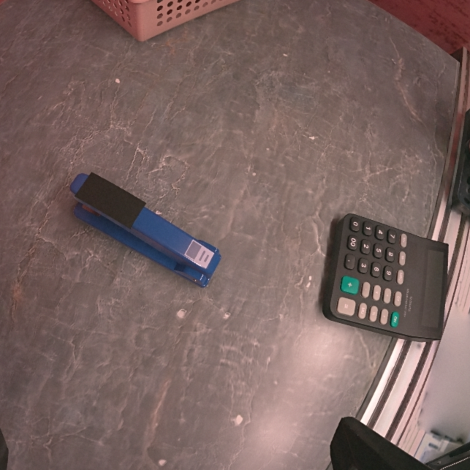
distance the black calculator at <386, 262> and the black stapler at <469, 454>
24.9 centimeters
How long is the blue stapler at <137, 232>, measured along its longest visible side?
14.9 centimeters
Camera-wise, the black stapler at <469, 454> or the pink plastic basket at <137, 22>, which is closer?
the black stapler
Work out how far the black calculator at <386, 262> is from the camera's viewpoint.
35.4 centimeters
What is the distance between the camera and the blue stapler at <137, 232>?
32.4 centimeters
